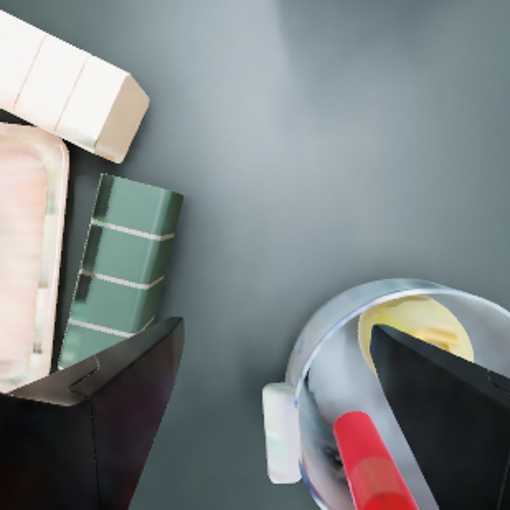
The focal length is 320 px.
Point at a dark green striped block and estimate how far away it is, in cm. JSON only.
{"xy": [127, 220], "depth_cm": 15.1}
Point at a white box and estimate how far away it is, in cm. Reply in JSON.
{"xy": [80, 91], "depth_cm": 14.8}
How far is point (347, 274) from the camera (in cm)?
18.9
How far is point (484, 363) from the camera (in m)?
0.177
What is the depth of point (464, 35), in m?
0.182
